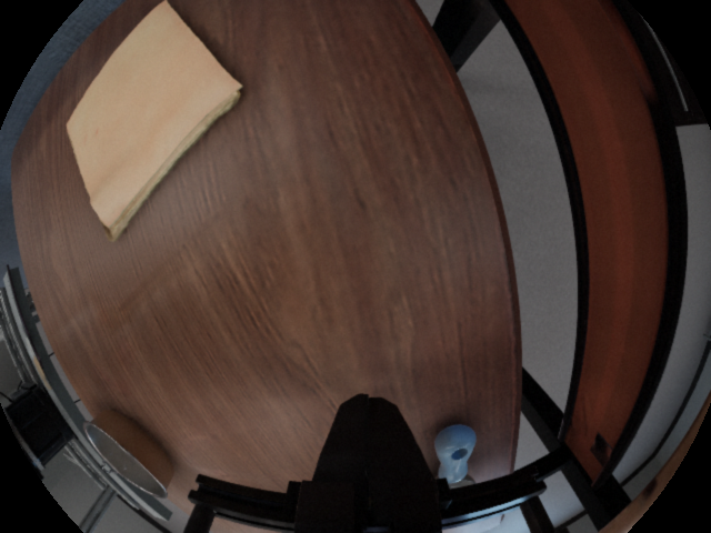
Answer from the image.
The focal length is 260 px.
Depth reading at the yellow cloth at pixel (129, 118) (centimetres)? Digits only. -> 8.0
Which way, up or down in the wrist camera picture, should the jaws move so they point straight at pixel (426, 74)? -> up
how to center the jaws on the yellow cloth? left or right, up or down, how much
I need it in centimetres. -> left: 11.6, up: 12.7
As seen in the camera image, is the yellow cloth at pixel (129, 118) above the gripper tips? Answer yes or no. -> yes
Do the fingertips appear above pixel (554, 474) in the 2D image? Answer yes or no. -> yes
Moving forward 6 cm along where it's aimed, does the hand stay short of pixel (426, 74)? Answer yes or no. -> no
